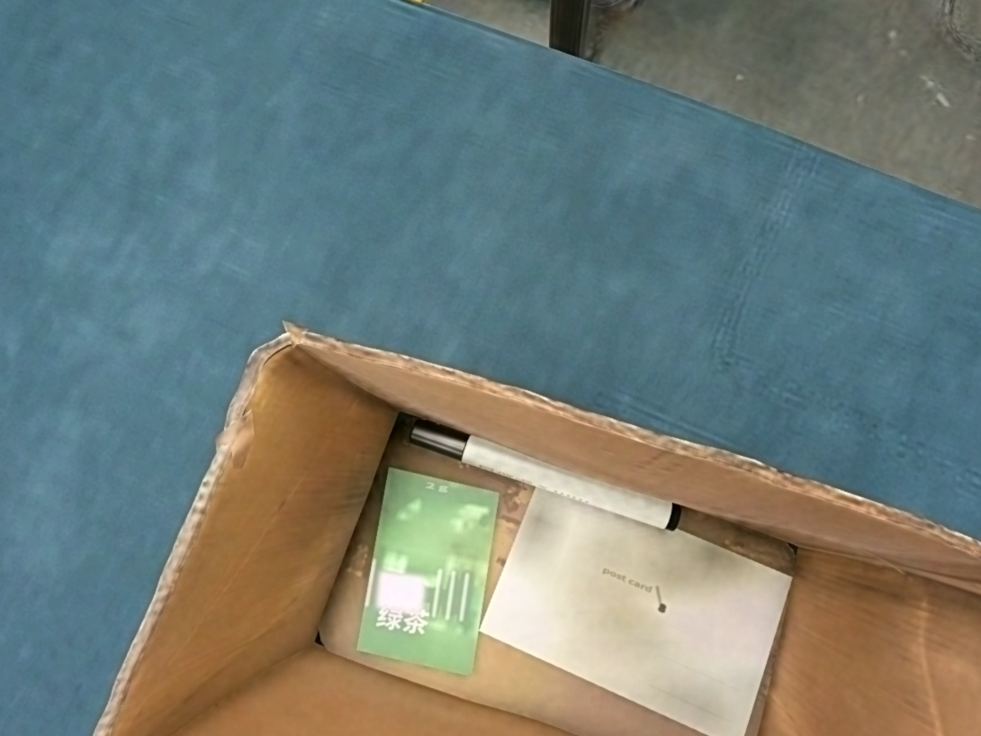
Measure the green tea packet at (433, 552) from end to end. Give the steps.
Physical span ≈ 9.1 cm
Opposite edges: (414, 662), (446, 480)
Apparent span = √((446 - 414)² + (662 - 480)²) = 185 px
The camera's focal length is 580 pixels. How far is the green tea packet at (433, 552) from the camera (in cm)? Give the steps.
Depth = focal length × physical span / apparent span = 580 × 9.1 / 185 = 28.5 cm
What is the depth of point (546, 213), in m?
0.346
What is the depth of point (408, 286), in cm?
34.0
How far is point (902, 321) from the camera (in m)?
0.327
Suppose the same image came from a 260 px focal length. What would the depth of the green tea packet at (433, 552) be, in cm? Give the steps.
Depth = focal length × physical span / apparent span = 260 × 9.1 / 185 = 12.8 cm
